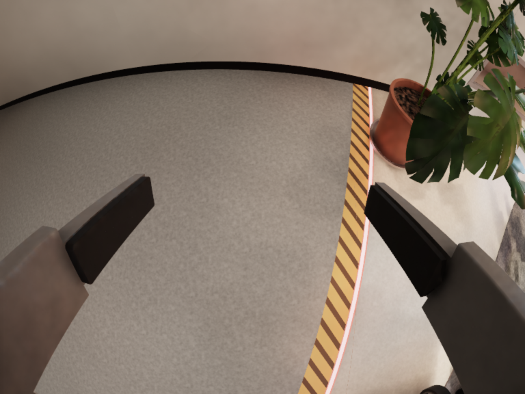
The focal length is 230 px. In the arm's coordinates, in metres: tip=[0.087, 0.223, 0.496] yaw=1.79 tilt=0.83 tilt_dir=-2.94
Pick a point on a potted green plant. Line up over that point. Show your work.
Potted green plant: at (436, 115)
Spot straight below the gripper: (254, 275)
Error right in the picture ~ 0.316 m
Error up in the picture ~ 0.233 m
Picture right, in the arm's axes = (cos(yaw), sin(yaw)) = (cos(1.79), sin(1.79)) = (-0.217, 0.976)
Picture up, in the arm's axes = (-sin(yaw), cos(yaw)) = (-0.976, -0.217)
Move = error right * picture right + error up * picture up = 0.316 * (-0.217, 0.976) + 0.233 * (-0.976, -0.217) = (-0.296, 0.258) m
Goal = tip + move = (0.087, 0.223) + (-0.296, 0.258) = (-0.209, 0.481) m
Length of the move = sqrt((-0.296)**2 + 0.258**2) = 0.393 m
Lined up already (within 0.02 m)? 0.393 >= 0.02, so no
